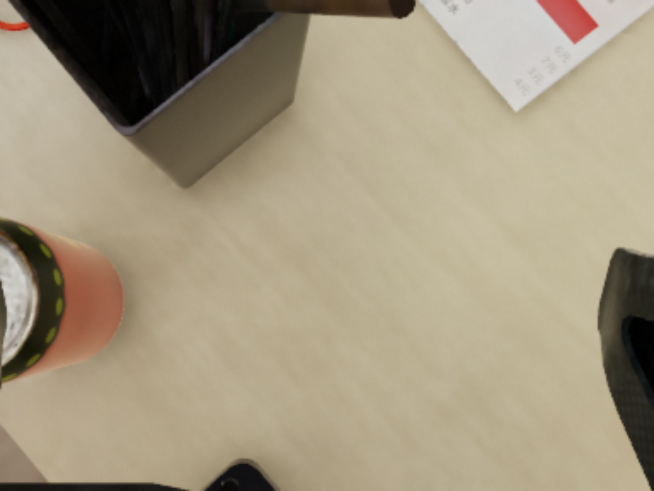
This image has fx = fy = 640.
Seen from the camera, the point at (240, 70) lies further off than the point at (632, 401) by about 14.2 cm.
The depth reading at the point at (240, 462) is 29.6 cm.
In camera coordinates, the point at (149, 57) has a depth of 26.5 cm.
